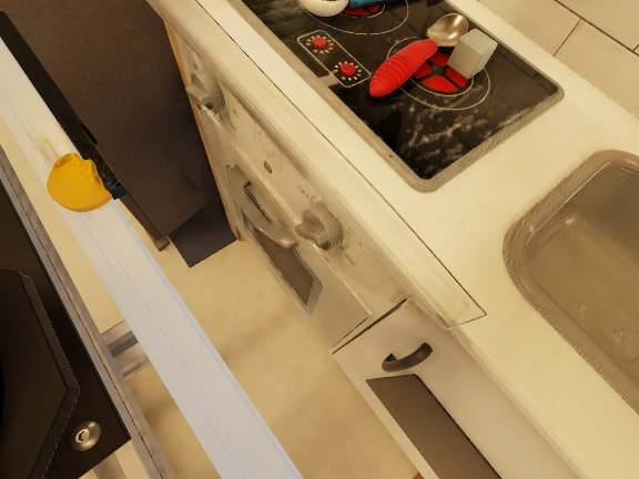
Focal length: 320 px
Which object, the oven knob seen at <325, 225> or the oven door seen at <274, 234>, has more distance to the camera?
the oven door
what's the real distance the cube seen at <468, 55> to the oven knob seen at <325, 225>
17.9 centimetres
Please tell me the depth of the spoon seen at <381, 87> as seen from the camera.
23.5 centimetres
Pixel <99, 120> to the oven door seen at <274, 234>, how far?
31.2 centimetres
